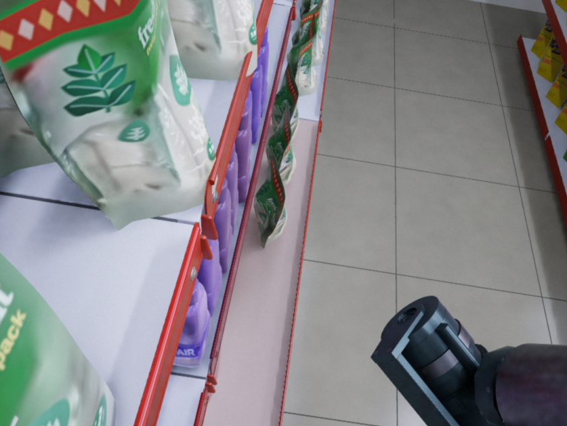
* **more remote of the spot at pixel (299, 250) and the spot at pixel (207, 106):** the spot at pixel (299, 250)
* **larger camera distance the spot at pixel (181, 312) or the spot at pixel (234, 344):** the spot at pixel (234, 344)
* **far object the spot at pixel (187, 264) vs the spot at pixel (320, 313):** the spot at pixel (320, 313)
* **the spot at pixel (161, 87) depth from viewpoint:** 30.8cm
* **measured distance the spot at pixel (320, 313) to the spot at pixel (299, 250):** 77.5cm
